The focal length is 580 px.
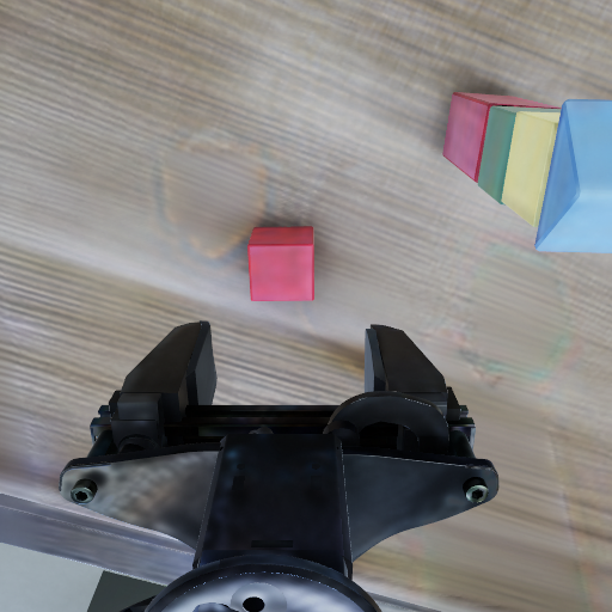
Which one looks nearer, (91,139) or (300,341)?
(91,139)

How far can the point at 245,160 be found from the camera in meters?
0.278

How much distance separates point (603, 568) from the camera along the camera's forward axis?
1.262ft

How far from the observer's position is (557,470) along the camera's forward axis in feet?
1.155

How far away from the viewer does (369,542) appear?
142 mm

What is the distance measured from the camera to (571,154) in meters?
0.145

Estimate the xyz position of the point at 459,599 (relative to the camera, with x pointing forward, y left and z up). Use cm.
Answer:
(39.8, -10.6, -20.2)

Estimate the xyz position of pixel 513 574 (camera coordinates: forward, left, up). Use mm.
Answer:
(388, -139, -180)

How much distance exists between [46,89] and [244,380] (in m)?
0.177

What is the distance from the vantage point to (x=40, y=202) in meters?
0.287

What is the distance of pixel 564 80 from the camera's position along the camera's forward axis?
26.2cm

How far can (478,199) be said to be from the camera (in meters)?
0.284

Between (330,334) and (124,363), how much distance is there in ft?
0.383

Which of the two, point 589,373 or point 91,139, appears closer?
point 91,139

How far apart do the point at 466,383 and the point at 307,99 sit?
17.7 centimetres

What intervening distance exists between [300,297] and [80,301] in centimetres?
12.3

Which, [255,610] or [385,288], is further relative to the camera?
[385,288]
